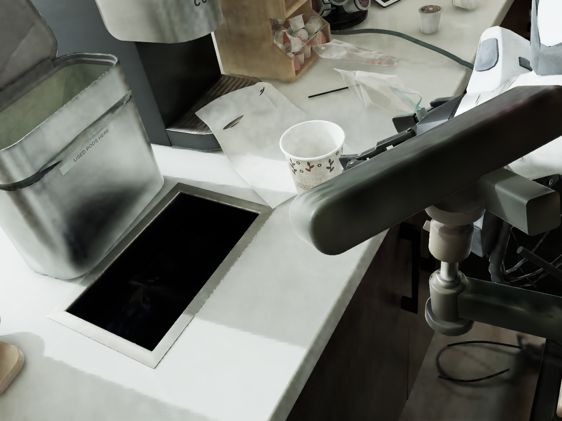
What's the range from the camera to the cable near (378, 31), in inches? Format: JSON
Answer:
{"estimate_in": 42.6}
Estimate the camera's range to the point at (423, 158). Measure in inches. Format: JSON
Answer:
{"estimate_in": 10.8}
Give me the depth of the paper towel near (258, 145). Measure in inches. Format: JSON
Answer:
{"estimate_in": 35.0}
Let me know whether the clear zip bag near (405, 98) is farther from the camera than 40 in. Format: JSON
Answer:
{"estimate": false}
Check which of the clear plastic wrapper near (365, 57) and the point at (414, 402) is farther from the camera. Format: JSON
Answer:
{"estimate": "point at (414, 402)"}
camera to the point at (21, 176) longer than camera to the point at (470, 50)? Format: JSON
Answer:
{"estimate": false}
